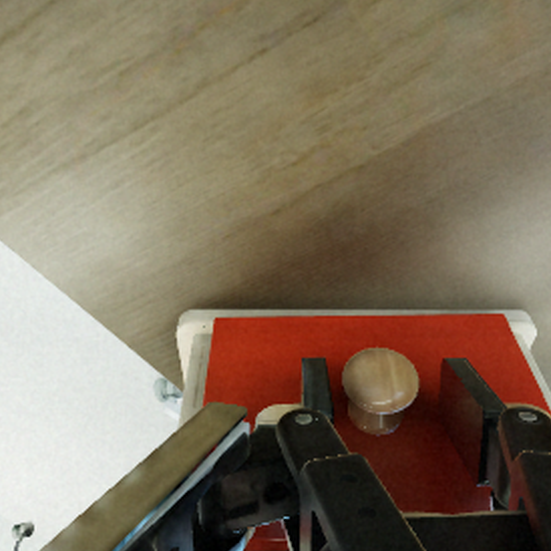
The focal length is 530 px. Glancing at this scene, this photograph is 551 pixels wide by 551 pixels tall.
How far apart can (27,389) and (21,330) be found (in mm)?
200

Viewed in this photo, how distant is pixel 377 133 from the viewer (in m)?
0.17

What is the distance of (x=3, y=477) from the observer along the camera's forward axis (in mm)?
1559

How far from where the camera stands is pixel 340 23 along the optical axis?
5.82 inches

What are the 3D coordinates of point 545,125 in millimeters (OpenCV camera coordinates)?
(87, -48, 164)

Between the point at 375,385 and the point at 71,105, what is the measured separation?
122 millimetres

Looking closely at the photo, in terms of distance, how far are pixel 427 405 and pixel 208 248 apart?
0.10 meters

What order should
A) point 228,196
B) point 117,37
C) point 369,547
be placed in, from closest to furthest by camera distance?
point 369,547, point 117,37, point 228,196

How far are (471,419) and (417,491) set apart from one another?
2.8 centimetres

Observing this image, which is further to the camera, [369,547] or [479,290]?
[479,290]

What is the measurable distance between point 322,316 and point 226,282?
0.04 metres

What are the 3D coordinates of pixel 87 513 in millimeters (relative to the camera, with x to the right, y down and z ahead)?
(-29, 37, 84)

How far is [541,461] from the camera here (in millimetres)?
92

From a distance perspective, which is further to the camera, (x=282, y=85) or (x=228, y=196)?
(x=228, y=196)

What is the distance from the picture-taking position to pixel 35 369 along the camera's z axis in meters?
1.28

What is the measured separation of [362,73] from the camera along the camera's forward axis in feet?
0.51

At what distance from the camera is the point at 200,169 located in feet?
0.58

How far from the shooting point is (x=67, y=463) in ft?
4.98

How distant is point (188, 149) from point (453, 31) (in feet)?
0.28

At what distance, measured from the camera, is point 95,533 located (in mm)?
79

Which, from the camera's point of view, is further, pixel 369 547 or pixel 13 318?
pixel 13 318

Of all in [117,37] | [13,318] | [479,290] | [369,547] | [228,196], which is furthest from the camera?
[13,318]

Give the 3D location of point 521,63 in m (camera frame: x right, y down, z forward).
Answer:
(0.073, -0.063, 0.153)
